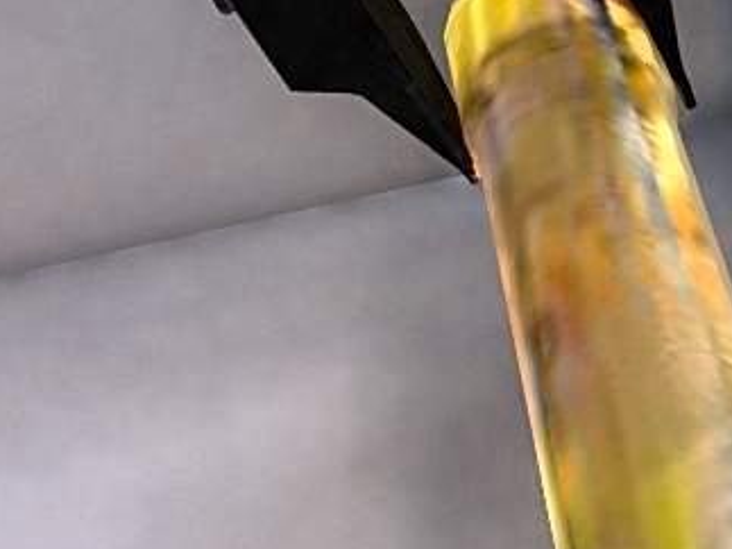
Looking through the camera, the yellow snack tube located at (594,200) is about 0.208 m away.
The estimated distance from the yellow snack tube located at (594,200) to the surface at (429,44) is 0.068 m.
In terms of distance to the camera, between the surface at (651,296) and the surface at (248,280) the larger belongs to the surface at (248,280).
